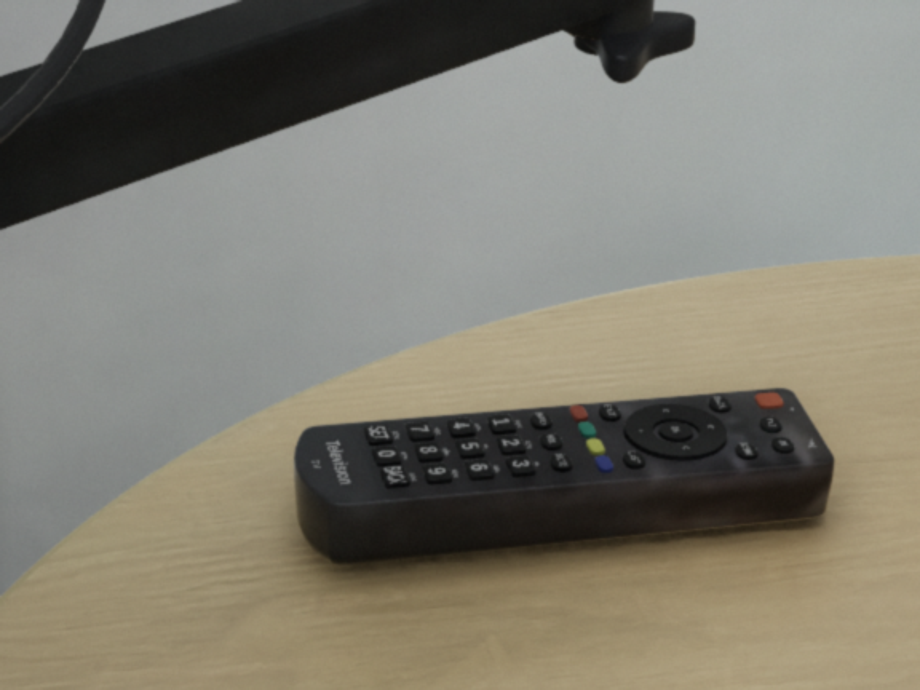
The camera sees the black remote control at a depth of 94.0 centimetres.
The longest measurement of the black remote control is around 16.1 centimetres.
